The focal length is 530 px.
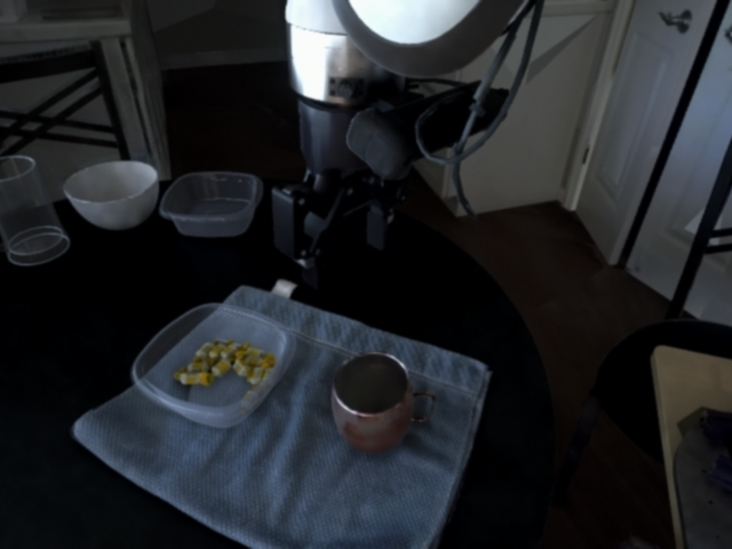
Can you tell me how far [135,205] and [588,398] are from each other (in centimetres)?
98.6

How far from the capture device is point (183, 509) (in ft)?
1.85

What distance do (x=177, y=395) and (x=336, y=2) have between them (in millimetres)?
558

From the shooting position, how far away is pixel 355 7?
24.7 cm

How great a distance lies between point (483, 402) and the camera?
68.2 cm

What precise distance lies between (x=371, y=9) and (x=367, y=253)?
2.323 feet

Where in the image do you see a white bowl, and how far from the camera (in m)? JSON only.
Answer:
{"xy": [127, 190], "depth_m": 1.056}

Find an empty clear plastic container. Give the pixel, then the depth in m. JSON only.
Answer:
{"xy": [212, 213], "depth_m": 1.042}

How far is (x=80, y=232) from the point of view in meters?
0.99

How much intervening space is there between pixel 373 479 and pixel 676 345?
893 millimetres

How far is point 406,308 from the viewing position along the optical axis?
2.721 ft

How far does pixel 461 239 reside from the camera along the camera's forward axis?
2322 millimetres

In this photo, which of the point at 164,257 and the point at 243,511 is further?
the point at 164,257

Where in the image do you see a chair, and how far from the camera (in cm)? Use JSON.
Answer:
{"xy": [617, 397], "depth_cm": 106.8}

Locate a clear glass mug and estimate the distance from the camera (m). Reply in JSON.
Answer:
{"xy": [23, 193], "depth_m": 0.845}

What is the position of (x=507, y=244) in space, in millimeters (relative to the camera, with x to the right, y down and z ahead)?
(617, -132, 2299)

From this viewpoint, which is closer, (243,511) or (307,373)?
(243,511)

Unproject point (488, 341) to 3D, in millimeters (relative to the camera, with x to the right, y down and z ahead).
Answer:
(180, 98, 773)

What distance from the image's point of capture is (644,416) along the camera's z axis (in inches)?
40.31

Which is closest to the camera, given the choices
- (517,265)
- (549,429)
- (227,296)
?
(549,429)

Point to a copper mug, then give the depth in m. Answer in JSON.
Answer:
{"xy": [386, 408], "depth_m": 0.662}

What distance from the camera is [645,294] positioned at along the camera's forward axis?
6.684ft
